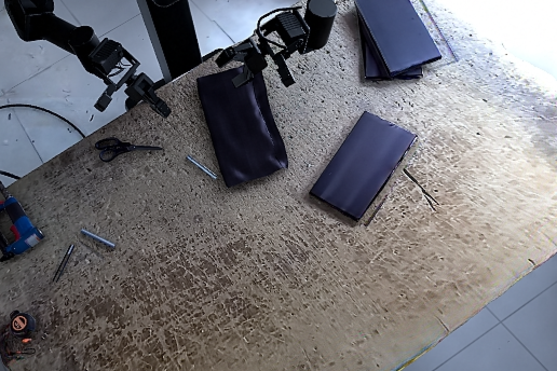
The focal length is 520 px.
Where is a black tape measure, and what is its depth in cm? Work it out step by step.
Pixel: (26, 326)
Edges: (16, 338), (25, 312)
Size in pixels = sqrt((25 - 16)^2 + (338 - 312)^2) = 28 px
Actual size ≈ 7.3 cm
Depth = focal length * actual size / size in pixels = 520 * 7.3 / 28 = 135.6 cm
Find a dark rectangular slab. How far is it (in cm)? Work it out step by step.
Pixel: (352, 170)
Edges: (338, 148), (388, 182)
Size in pixels = sqrt((388 - 338)^2 + (182 - 148)^2) = 60 px
Actual size ≈ 17.1 cm
Depth = focal length * actual size / size in pixels = 520 * 17.1 / 60 = 148.2 cm
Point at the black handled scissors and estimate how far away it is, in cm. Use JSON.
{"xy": [125, 149], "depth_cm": 163.8}
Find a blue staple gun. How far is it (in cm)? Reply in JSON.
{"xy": [29, 233], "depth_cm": 152.5}
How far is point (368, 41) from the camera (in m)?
1.65
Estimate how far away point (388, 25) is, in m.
1.63
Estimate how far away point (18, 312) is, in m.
1.44
